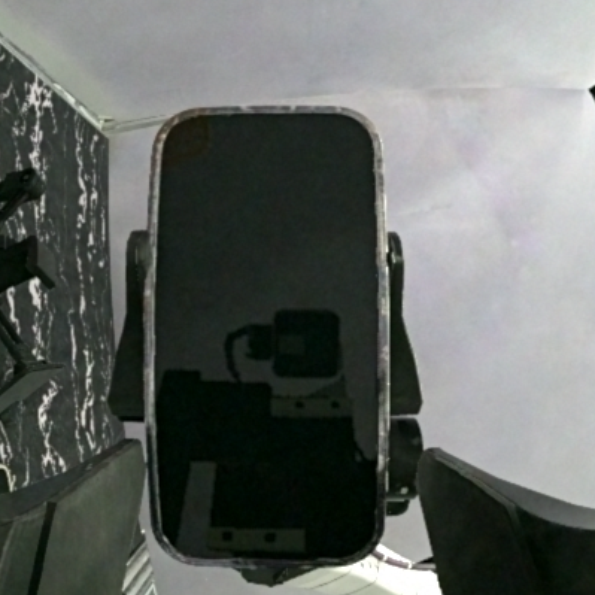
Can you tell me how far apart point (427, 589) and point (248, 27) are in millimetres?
687

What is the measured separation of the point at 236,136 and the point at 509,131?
77.1cm

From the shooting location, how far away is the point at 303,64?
0.698 metres

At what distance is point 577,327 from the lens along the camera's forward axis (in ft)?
2.302

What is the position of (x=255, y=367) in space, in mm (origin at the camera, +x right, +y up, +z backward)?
(-13, -21, -145)

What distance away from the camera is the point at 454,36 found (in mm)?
618

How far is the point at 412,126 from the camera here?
31.04 inches

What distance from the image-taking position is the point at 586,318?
2.300 ft

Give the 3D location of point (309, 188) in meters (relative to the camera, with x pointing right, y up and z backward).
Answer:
(0.004, 0.035, -0.151)

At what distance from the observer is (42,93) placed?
55.0 cm

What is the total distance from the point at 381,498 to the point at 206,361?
7.0cm

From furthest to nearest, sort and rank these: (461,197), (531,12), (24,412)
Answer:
(461,197) > (531,12) > (24,412)

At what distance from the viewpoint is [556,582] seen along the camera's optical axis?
0.217 ft

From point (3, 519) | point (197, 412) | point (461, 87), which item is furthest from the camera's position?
point (461, 87)

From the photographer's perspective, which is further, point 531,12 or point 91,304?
point 91,304

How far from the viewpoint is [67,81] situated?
2.092 feet

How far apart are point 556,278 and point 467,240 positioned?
0.165 m

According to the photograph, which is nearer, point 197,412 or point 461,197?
point 197,412

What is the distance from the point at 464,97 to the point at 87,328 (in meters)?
0.748

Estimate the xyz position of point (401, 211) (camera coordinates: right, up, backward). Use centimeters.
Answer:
(16.7, 14.0, -75.7)

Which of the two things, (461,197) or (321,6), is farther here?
(461,197)

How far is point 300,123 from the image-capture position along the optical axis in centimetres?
15.3
